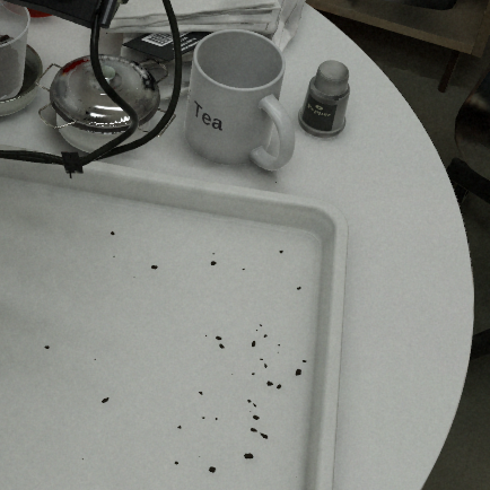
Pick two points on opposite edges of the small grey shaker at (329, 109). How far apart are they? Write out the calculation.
Real span: about 3.9 cm
Opposite edges: (303, 103), (345, 113)
Span in pixels = sqrt((345 - 303)^2 + (113 - 103)^2) = 43 px
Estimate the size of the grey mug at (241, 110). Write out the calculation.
Real span: about 12.1 cm
Opposite edges: (235, 164), (252, 31)
Span in pixels = sqrt((252 - 235)^2 + (164 - 31)^2) = 134 px
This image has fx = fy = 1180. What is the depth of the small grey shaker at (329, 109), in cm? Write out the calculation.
Depth = focal length * real span / span in pixels = 1180 * 3.9 / 43 = 107.0 cm
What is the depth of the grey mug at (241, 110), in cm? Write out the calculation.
Depth = focal length * real span / span in pixels = 1180 * 12.1 / 134 = 106.6 cm
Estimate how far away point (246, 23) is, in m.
1.118
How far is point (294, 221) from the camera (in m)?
1.013
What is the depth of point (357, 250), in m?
1.017
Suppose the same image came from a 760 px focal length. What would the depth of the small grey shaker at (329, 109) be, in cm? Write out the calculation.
Depth = focal length * real span / span in pixels = 760 * 3.9 / 43 = 68.9 cm
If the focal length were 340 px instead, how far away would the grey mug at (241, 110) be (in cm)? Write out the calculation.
Depth = focal length * real span / span in pixels = 340 * 12.1 / 134 = 30.7 cm
